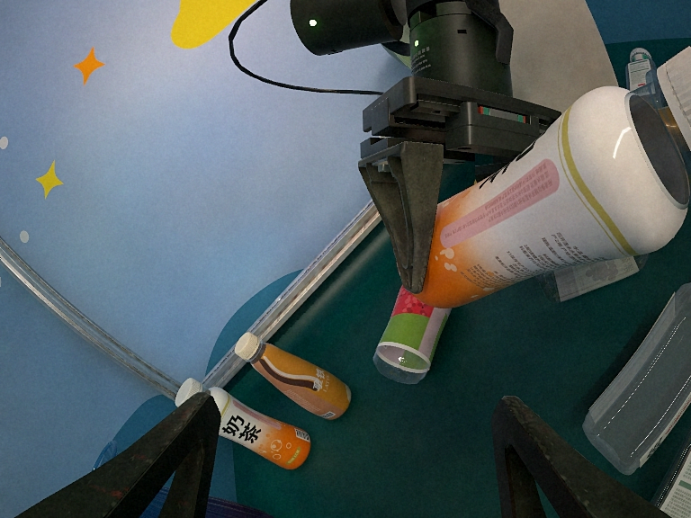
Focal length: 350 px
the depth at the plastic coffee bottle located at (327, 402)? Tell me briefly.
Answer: I'd say 39.8 centimeters.
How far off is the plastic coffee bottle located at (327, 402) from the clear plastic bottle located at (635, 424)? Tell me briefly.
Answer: Straight line: 33.3 centimeters.
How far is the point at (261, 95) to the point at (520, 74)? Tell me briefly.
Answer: The distance is about 38.9 centimeters.
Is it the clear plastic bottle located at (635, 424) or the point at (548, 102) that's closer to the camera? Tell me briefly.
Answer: That would be the clear plastic bottle located at (635, 424).
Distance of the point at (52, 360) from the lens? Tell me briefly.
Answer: 40.0 centimeters or so.
